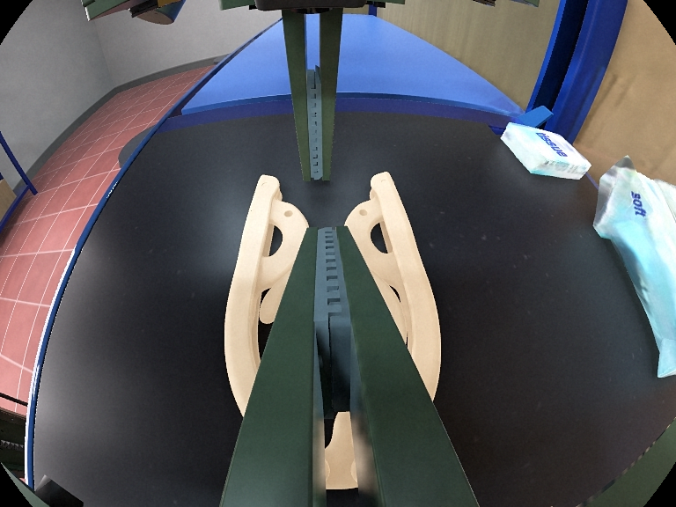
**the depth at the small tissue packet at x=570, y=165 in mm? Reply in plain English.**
Around 140mm.

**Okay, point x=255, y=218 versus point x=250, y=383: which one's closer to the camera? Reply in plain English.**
The closer one is point x=250, y=383.

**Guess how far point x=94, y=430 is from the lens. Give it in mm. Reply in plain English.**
Maybe 61mm.

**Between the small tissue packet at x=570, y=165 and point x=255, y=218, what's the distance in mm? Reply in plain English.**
I get 210mm.

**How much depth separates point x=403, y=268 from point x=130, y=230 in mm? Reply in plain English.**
24mm more distance.

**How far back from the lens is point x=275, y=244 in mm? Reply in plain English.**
116mm or so.

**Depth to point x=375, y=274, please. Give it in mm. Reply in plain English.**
Around 98mm.

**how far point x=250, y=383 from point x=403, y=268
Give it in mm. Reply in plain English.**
They're about 64mm apart.

